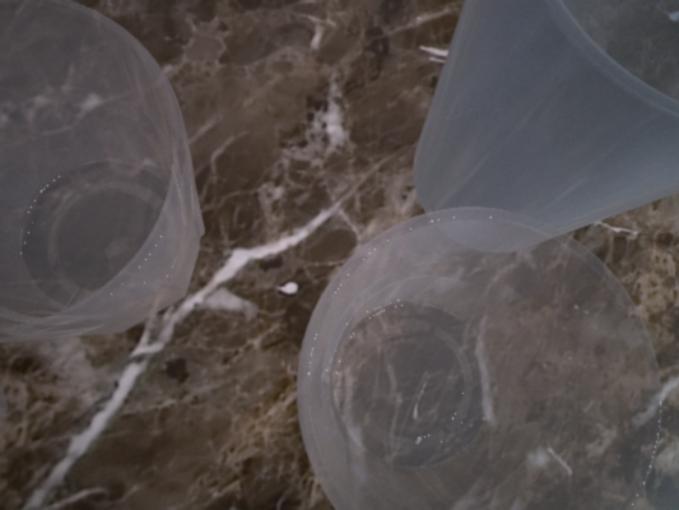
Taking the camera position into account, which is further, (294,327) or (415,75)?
(415,75)

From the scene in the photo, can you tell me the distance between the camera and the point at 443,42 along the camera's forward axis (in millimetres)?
253

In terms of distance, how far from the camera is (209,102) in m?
0.24

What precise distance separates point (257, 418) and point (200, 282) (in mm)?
54

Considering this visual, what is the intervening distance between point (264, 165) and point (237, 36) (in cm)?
5.6

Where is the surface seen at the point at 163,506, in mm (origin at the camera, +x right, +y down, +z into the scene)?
(-61, 87, 209)

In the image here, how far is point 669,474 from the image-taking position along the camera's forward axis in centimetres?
22.4

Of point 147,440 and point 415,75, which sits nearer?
point 147,440

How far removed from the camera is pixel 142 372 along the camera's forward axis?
218mm

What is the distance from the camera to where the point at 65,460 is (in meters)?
0.21

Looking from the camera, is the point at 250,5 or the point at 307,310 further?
the point at 250,5

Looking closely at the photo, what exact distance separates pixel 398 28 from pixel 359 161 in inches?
2.41

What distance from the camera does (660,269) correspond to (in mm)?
240

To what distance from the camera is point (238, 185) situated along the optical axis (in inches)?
9.21

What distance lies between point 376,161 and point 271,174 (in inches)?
1.64

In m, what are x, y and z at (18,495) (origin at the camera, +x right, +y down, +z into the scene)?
(-0.109, 0.082, 0.207)

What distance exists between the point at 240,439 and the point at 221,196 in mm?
90

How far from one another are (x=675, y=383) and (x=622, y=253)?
54mm

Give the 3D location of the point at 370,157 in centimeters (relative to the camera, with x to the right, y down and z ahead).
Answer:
(1.2, -3.9, 24.0)

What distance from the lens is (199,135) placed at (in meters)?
0.24

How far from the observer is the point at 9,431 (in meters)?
0.21
